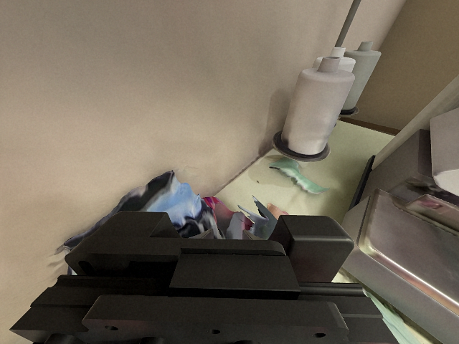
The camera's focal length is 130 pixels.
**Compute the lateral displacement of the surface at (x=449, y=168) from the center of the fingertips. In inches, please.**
right 9.9in

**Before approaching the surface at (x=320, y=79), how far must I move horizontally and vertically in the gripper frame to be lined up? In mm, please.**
right 147mm and up 167mm

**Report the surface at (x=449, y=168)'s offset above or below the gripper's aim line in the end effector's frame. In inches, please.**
up 2.6in

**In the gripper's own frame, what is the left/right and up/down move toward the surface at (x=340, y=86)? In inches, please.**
right 7.0in and up 6.2in

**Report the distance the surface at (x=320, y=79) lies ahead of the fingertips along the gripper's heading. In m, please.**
0.159m

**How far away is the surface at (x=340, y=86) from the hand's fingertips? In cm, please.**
28.1cm

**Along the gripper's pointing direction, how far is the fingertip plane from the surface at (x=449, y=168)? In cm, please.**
3.8cm

